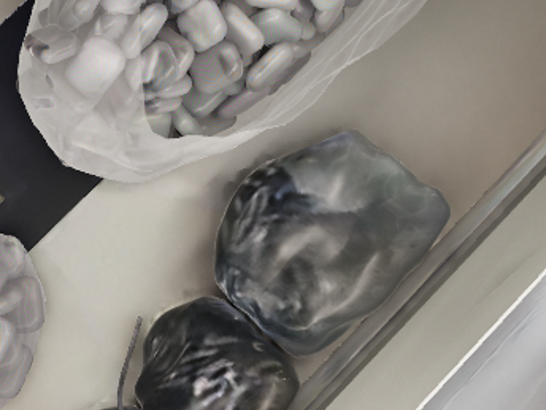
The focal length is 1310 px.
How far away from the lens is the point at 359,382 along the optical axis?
28.11 inches

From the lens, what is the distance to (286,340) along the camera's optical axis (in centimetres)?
137.4

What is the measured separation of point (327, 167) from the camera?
1371mm

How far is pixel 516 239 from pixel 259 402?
0.61 m

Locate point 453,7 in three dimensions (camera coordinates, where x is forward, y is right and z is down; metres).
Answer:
(1.522, 0.209, -0.230)

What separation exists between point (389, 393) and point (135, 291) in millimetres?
749

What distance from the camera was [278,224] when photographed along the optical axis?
1.35 metres

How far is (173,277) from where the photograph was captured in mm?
1442

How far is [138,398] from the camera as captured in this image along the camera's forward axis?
4.417 ft

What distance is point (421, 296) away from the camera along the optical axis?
2.401 ft

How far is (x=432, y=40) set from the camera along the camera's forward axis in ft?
4.97

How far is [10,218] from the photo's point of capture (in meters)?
1.42

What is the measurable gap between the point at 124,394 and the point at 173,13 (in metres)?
0.41

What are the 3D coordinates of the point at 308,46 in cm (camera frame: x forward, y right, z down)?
(142.6, 3.9, -17.2)

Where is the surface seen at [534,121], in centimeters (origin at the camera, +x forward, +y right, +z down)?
(152.3, 30.2, -9.7)
